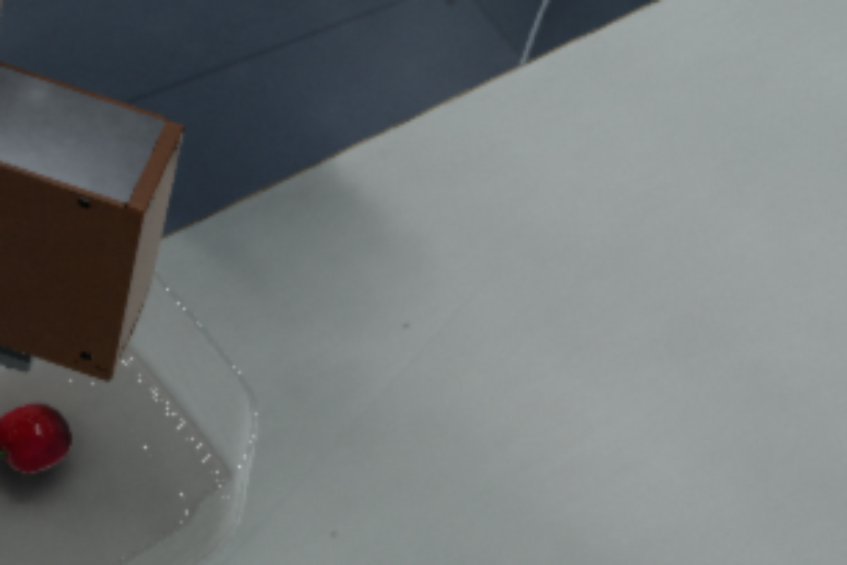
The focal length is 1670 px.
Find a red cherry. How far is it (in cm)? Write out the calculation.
Location: (51, 433)
Edges: (4, 451), (65, 420)
Size in pixels = sqrt((65 - 4)**2 + (451 - 420)**2) = 68 px
Physical size ~ 3.0 cm
Distance = focal length * physical size / size in pixels = 1670 * 3.0 / 68 = 73.7 cm
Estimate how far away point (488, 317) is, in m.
0.779
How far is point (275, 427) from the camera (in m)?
0.746
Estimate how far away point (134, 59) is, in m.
1.940
